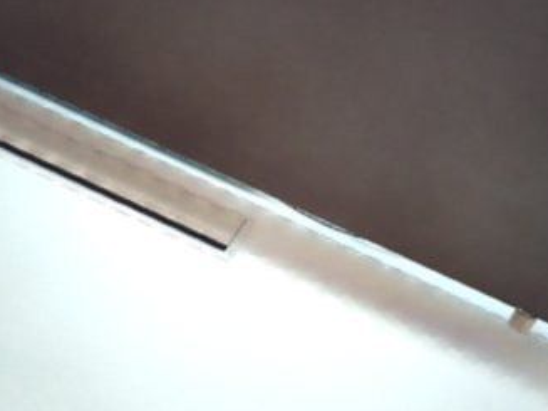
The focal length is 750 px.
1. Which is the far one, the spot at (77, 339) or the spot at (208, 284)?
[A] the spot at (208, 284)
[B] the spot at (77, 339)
A
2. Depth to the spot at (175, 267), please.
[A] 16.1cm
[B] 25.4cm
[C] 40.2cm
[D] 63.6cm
D
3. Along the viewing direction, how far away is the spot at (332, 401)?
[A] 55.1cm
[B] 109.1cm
A
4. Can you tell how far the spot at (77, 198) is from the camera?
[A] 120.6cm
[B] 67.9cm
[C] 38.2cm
B
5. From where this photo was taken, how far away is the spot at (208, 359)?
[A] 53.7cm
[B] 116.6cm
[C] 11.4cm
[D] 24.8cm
A
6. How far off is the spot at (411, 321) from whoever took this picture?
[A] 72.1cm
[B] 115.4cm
A
